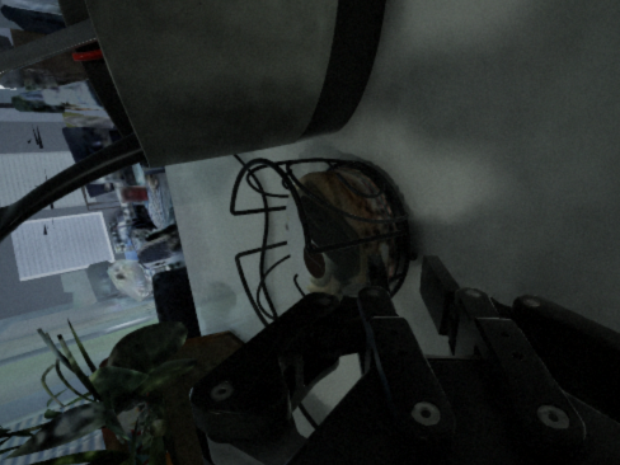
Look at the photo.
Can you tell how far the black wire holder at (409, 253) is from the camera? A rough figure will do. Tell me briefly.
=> 0.21 meters.
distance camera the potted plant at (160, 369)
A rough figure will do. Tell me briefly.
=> It's 0.44 meters away.
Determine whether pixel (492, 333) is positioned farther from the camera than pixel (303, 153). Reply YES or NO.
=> NO
